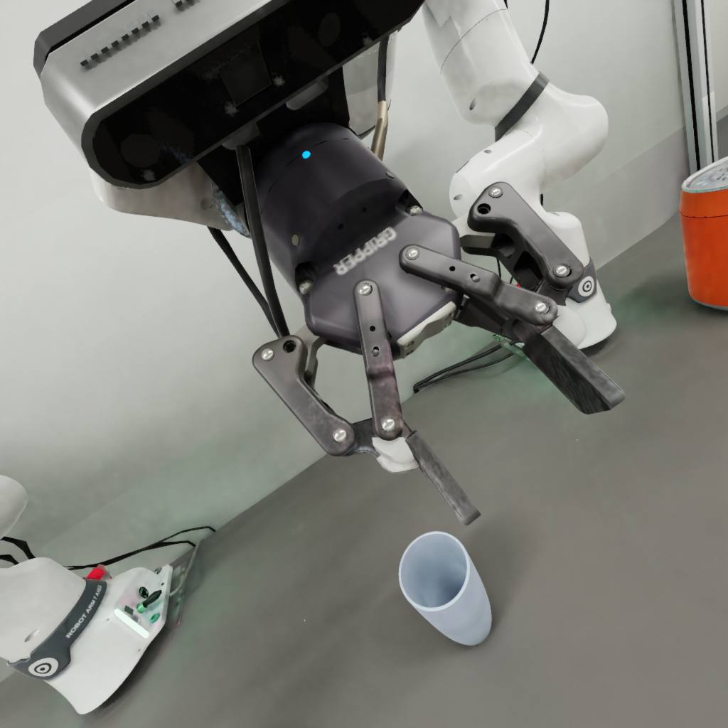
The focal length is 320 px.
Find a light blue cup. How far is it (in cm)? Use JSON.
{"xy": [458, 589], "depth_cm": 38.5}
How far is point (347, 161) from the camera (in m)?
0.131
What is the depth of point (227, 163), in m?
0.133
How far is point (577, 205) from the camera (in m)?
0.819
